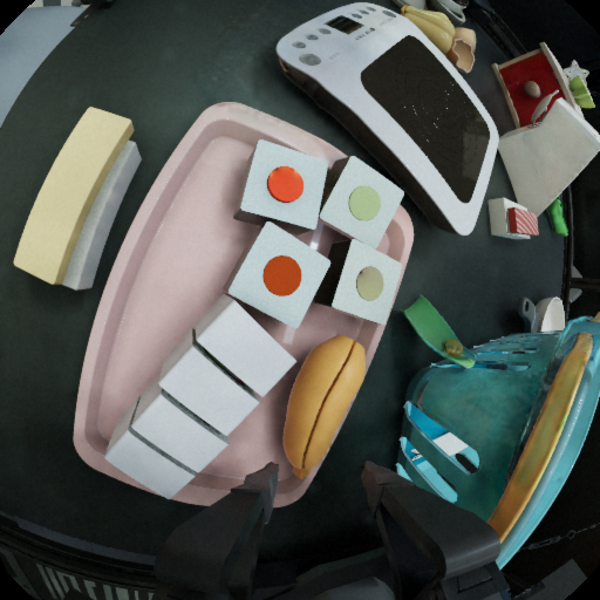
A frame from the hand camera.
Input: depth of point (x=411, y=256)
Answer in millimetres.
Output: About 184 millimeters
Input: How far apart sideways are the gripper tips and point (x=211, y=124), and in what direction in millimetres?
Output: Left by 55 millimeters
Input: How deep is point (x=428, y=279) relative to the fingertips, in the gripper's pointing direction in millimetres?
Output: About 89 millimeters
Input: how far away is point (x=211, y=124) from the camera in this shot
Answer in millimetres.
Output: About 115 millimeters
